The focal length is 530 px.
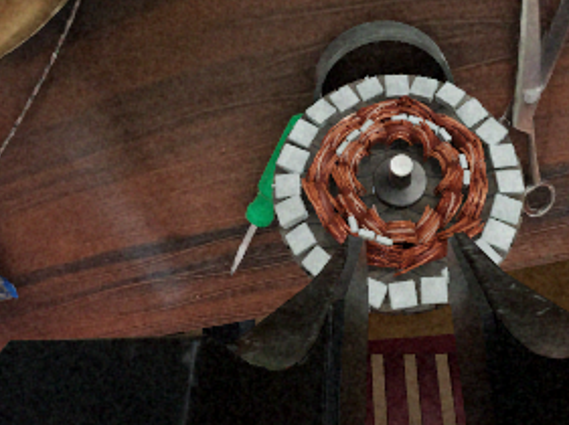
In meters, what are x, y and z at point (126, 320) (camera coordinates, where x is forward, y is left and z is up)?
(0.403, 0.126, -0.081)

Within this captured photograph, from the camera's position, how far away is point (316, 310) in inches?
3.75

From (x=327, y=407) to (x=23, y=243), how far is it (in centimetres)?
33.1

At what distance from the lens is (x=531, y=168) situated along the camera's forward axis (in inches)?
11.57

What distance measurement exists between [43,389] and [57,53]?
26.8 cm

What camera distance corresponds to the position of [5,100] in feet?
0.92

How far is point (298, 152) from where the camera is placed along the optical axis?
239mm

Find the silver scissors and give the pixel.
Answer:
(533, 57)

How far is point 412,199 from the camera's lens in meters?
0.22

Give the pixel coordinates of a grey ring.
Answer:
[410,33]

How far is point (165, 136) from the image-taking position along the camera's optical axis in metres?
0.30

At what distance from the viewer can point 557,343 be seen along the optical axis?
63 mm

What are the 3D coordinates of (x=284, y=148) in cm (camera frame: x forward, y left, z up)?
(24.0, 0.0, 2.9)

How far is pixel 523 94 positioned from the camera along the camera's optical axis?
0.860 ft
